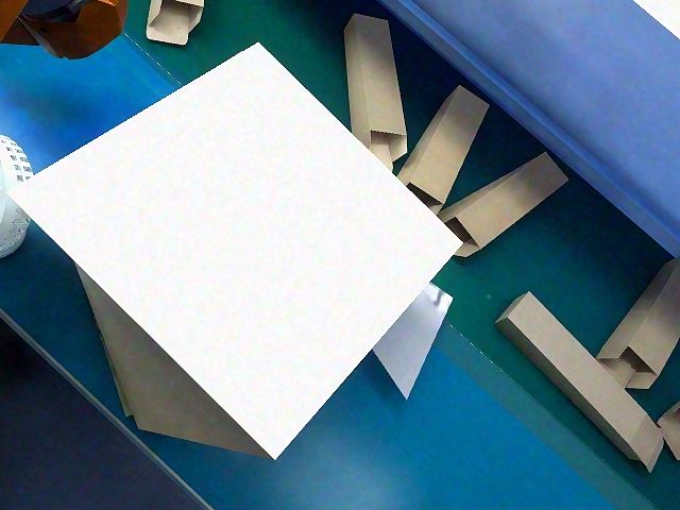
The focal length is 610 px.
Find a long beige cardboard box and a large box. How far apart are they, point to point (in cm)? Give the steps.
Long beige cardboard box: pixel (528, 330), depth ≈ 93.0 cm
Large box: pixel (261, 183), depth ≈ 66.5 cm
Difference in the image plane ≈ 42.2 cm
Depth difference = 93.0 - 66.5 = 26.5 cm
Distance = √(difference in the image plane² + depth difference²) = √(42.2² + 26.5²) = 49.8 cm
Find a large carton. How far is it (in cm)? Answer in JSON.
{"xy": [147, 374], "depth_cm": 66.6}
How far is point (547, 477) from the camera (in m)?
0.877
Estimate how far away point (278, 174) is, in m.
0.676
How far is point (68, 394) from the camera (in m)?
1.459
